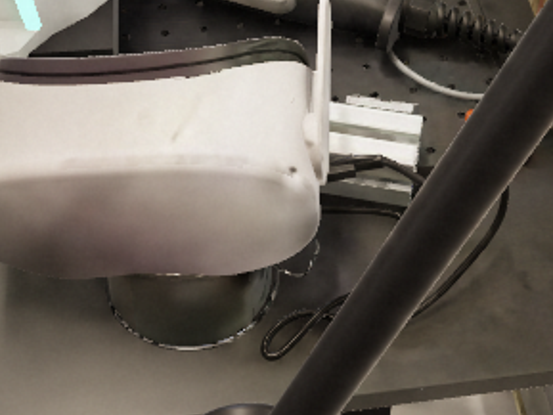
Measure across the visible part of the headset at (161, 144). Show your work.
Physical span ≈ 11.1 cm
Endpoints: (155, 51), (170, 273)
Span in pixels = sqrt((170 - 155)^2 + (273 - 51)^2) = 223 px
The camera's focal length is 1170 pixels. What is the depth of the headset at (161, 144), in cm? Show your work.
Distance = focal length * physical span / span in pixels = 1170 * 11.1 / 223 = 58.2 cm
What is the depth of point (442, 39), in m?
0.772
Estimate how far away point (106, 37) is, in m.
0.690
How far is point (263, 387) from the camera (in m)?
0.614
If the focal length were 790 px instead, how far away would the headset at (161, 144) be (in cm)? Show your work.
Distance = focal length * physical span / span in pixels = 790 * 11.1 / 223 = 39.3 cm
